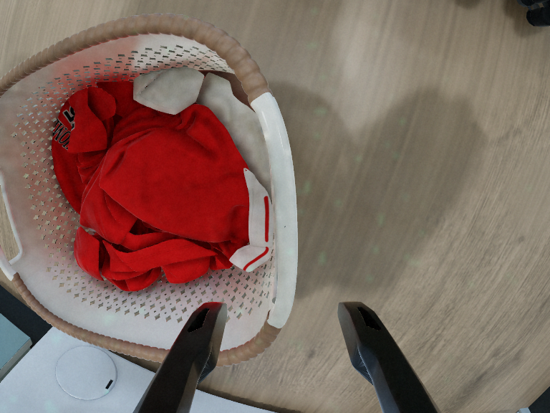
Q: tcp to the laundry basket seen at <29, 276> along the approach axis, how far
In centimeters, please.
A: 10.6 cm
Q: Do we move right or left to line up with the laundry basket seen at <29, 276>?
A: Left
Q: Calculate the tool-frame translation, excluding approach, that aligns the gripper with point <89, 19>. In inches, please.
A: Left 8.9 in, up 9.1 in
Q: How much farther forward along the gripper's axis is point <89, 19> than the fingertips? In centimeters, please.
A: 18.8 cm
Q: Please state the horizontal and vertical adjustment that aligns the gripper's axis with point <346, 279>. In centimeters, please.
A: Right 7.9 cm, down 8.4 cm
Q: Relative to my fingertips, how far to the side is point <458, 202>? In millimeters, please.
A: Right 196 mm
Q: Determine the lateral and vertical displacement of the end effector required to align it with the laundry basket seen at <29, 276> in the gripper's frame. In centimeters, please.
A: Left 25.8 cm, down 5.5 cm
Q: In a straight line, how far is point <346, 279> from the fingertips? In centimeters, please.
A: 23.1 cm
